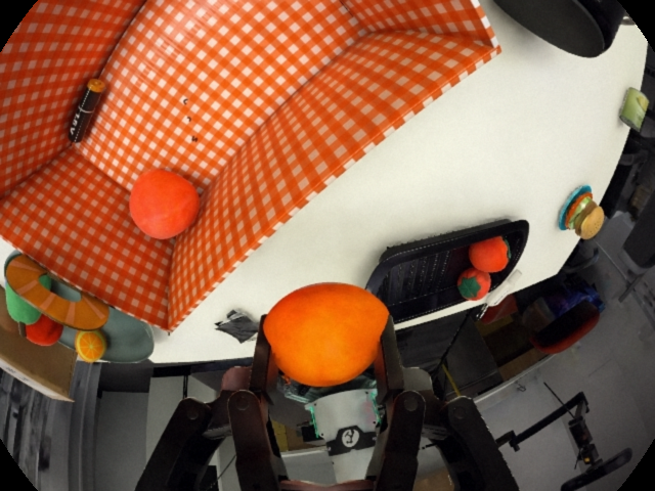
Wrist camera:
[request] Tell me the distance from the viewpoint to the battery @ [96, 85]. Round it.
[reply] It's about 10 cm away.
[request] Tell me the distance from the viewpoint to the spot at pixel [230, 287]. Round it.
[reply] It's about 28 cm away.
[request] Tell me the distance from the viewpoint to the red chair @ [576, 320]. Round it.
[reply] It's about 83 cm away.
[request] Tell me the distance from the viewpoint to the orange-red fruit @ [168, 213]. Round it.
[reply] It's about 14 cm away.
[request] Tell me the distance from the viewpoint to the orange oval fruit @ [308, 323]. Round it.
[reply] It's about 9 cm away.
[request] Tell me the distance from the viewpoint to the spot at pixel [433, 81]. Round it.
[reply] It's about 9 cm away.
